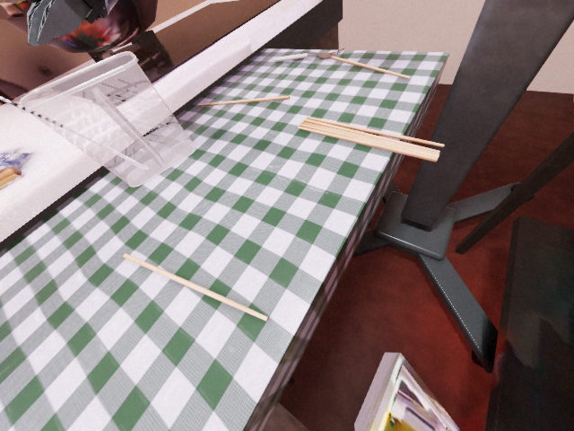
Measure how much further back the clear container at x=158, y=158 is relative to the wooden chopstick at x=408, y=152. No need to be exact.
Around 11 centimeters.
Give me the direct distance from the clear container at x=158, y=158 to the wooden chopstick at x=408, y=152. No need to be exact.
Around 43 centimeters.
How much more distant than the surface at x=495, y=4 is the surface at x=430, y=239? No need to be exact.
Around 49 centimeters.
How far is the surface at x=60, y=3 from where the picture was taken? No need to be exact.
Around 27 centimeters.
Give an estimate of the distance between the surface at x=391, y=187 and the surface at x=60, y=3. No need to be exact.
Around 108 centimeters.
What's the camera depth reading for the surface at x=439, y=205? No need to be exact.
Around 65 centimeters.
